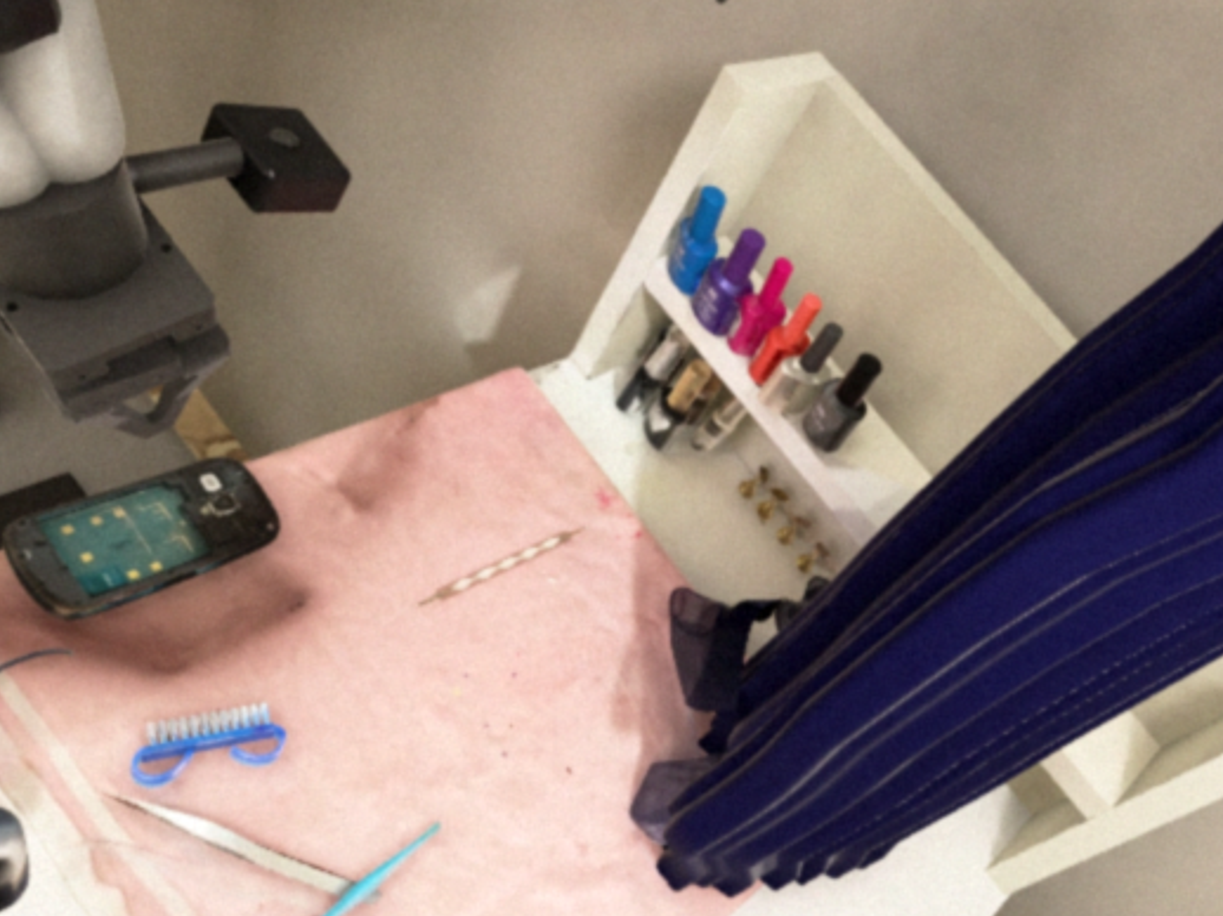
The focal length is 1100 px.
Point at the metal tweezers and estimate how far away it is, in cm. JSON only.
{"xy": [305, 874], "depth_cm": 52.2}
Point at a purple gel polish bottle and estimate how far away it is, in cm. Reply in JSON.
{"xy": [716, 319], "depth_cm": 67.5}
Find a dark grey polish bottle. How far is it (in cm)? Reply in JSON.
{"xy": [827, 430], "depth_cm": 66.1}
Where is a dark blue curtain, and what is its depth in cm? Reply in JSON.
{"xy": [1127, 539], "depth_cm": 33.8}
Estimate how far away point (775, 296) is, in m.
0.649
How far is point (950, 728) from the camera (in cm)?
44.5
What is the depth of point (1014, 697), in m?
0.451
